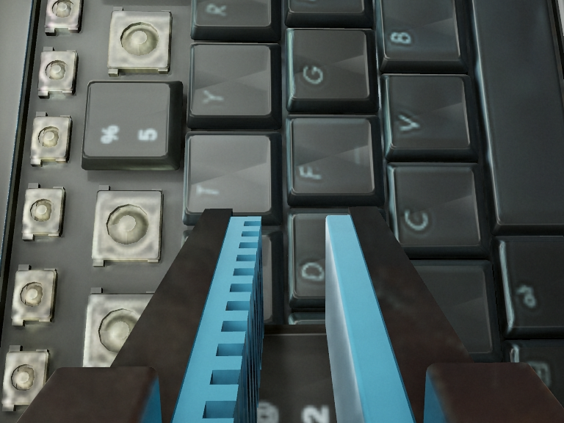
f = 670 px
Given 5 cm, is the spot at <217, 156> nearer the camera than that? (Y/N)
N
Need depth of the spot at <288, 369> from the camera. (Unit: cm) Just the number.
8.8
Length of the straight line joining the spot at <288, 369> and the spot at <65, 155> (cm)? Just the number.
6.2
Of the spot at <320, 271> and the spot at <361, 259>, which has the smaller depth?
spot at <361, 259>
